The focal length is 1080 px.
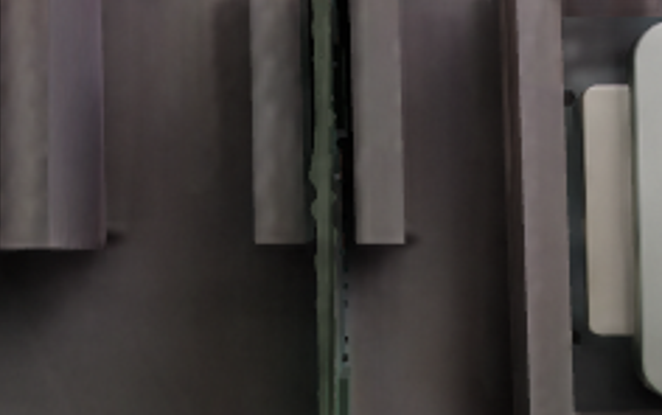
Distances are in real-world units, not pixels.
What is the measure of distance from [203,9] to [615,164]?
0.176 feet

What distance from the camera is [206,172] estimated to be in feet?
0.439

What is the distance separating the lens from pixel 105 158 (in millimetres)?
134

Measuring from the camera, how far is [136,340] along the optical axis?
0.134m

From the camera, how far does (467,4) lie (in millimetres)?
133

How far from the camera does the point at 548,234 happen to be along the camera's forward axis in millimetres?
120

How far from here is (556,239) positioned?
4.71 inches

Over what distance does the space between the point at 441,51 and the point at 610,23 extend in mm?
21

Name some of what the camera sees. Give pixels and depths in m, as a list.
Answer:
- green memory stick (332, 323): 0.103 m

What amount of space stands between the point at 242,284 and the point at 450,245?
0.026 m

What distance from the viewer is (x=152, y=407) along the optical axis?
0.133 m

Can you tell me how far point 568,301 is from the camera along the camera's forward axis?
120 mm

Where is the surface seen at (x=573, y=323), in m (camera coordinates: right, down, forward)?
(0.027, 0.013, 0.121)

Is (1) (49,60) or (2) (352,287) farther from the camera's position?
(2) (352,287)

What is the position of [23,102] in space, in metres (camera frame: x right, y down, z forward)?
(-0.031, -0.011, 0.110)

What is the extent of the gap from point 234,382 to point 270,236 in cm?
3.1
